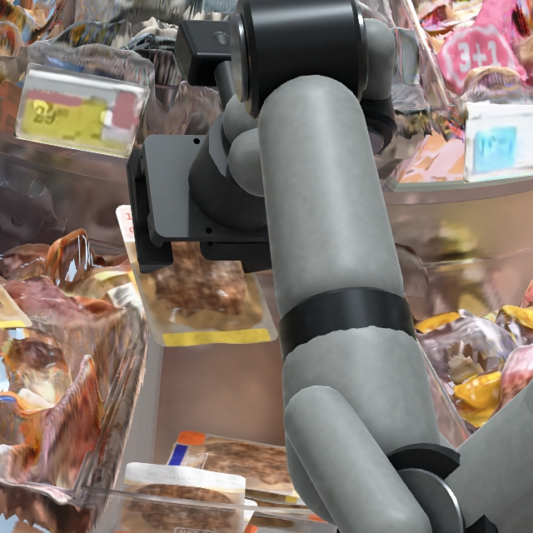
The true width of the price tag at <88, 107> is 0.05 metres.
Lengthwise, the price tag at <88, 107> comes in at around 0.08 metres.
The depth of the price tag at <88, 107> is 1.38 metres.
